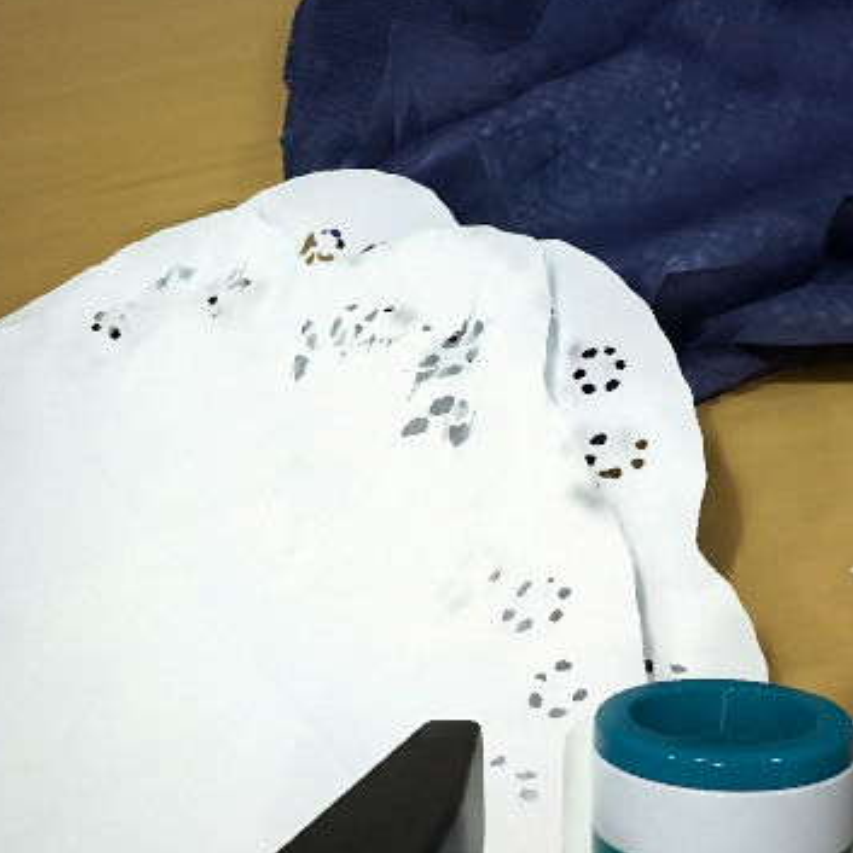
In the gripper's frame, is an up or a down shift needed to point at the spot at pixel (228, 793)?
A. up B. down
B
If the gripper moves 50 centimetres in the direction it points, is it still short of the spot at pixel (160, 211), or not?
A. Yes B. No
B
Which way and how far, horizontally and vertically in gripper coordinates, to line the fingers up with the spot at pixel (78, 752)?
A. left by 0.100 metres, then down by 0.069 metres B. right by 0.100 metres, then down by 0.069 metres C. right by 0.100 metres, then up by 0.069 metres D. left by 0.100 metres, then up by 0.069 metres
A
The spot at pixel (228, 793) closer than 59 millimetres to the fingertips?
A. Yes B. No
B
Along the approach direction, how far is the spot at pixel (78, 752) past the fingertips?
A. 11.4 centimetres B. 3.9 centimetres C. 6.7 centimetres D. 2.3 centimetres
A
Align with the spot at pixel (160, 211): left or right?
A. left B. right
A
